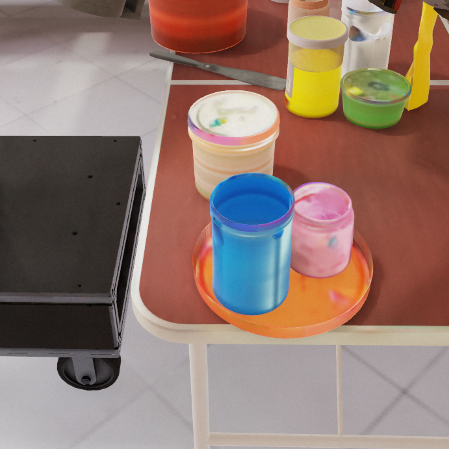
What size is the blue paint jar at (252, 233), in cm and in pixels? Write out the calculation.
Physical size ≈ 17.6 cm
Endpoints: (252, 172), (252, 315)
Size in pixels = 315 − 172 = 143 px
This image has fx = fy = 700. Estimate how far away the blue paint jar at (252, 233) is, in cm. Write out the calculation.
Depth = focal length × physical size / size in pixels = 700 × 17.6 / 143 = 86.2 cm
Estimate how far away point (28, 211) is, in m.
1.48
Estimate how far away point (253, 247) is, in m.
0.80
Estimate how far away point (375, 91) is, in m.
1.20
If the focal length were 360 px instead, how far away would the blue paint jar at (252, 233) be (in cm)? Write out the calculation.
Depth = focal length × physical size / size in pixels = 360 × 17.6 / 143 = 44.3 cm
